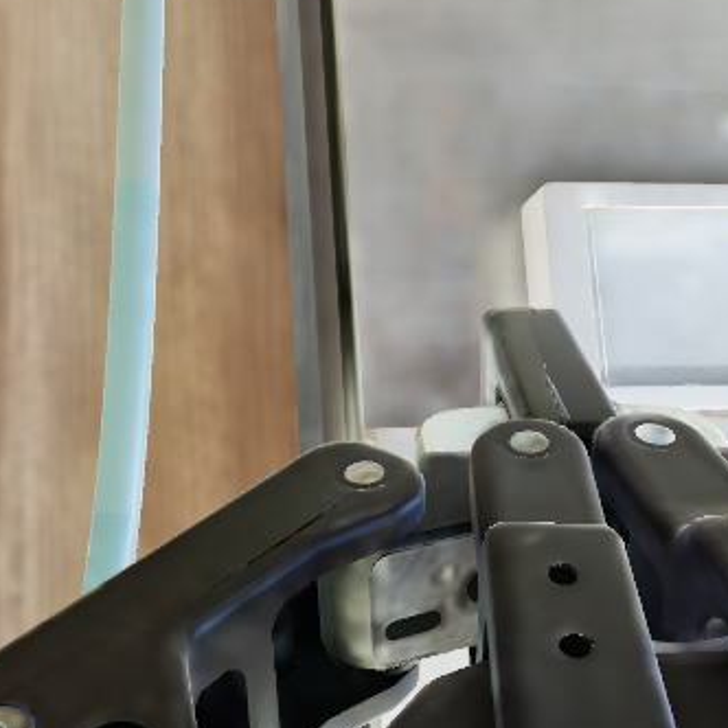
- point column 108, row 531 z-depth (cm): 20.8
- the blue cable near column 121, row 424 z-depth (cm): 21.2
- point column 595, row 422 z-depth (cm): 13.4
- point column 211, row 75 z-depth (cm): 26.9
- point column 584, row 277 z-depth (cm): 24.8
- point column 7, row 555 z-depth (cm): 23.6
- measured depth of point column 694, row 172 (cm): 27.6
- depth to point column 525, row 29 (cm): 27.6
